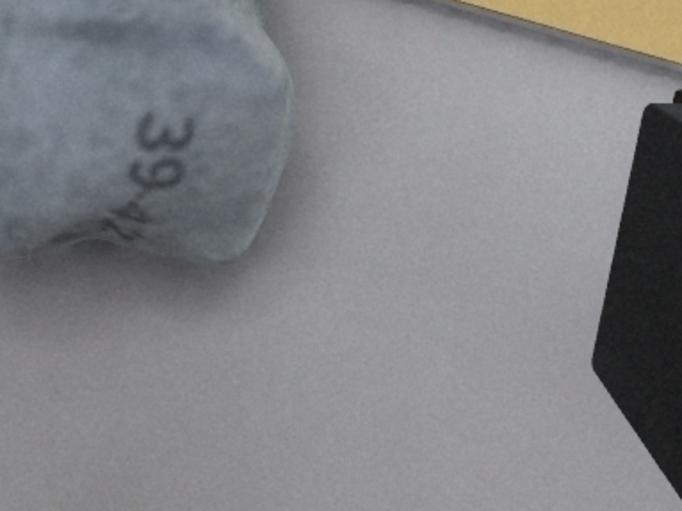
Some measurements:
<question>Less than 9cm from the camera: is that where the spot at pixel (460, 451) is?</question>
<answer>no</answer>
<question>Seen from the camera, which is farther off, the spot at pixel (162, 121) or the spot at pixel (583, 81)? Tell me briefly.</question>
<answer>The spot at pixel (583, 81), I'd say.</answer>
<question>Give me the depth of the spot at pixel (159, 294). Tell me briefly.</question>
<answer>Looks like 19.7cm.</answer>
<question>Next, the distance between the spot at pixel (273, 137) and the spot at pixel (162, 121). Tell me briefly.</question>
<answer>roughly 2.2cm</answer>
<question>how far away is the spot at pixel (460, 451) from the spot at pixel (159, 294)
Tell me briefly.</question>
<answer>Around 7.4cm, point to point.</answer>
